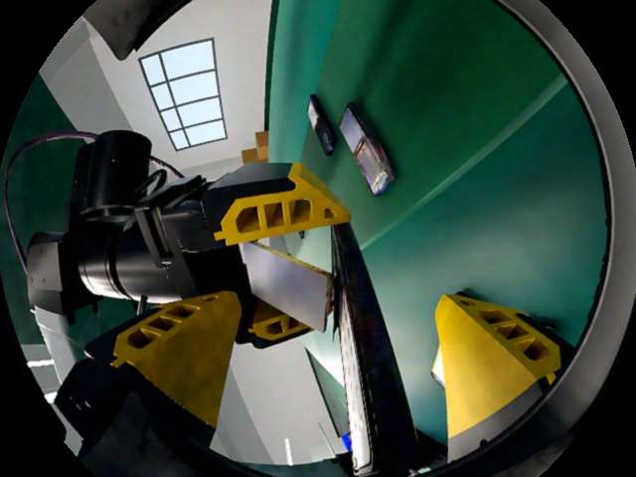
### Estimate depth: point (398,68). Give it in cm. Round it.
16

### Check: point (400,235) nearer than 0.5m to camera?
Yes.

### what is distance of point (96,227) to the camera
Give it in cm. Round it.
12

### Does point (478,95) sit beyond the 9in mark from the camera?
No.

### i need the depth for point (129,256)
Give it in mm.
99

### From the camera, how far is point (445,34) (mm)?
96

